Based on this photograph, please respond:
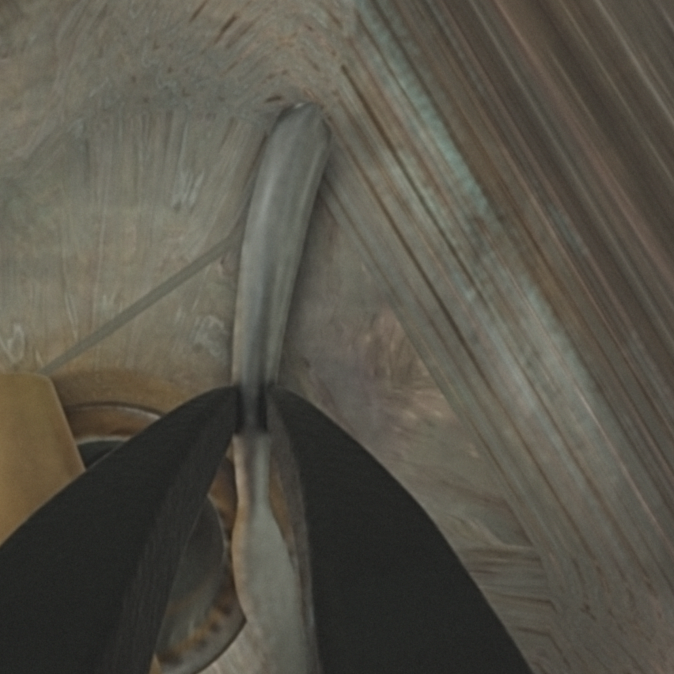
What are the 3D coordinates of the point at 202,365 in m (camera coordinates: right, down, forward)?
(-0.049, 0.011, 0.154)

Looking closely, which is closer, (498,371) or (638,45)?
(638,45)

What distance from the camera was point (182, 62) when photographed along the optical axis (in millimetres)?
146

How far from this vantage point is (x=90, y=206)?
5.71 inches

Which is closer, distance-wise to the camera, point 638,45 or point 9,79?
point 638,45

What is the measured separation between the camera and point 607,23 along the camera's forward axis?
0.094 meters

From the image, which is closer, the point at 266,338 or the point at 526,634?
the point at 266,338

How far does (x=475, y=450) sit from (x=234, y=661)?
0.400 feet

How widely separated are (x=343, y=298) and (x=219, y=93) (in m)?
0.080

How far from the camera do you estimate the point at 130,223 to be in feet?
0.484

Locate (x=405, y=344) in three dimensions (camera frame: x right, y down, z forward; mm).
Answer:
(22, 3, 159)

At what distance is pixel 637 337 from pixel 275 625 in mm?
133

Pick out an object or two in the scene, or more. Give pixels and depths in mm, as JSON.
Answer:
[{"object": "metal utensil", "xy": [266, 258], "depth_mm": 127}]

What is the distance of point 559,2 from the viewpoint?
0.325 feet

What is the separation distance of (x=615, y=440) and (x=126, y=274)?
16.9 cm

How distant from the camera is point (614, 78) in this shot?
0.099 meters

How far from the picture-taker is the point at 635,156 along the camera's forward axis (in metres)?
0.104

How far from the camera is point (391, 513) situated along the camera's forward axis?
0.065 metres
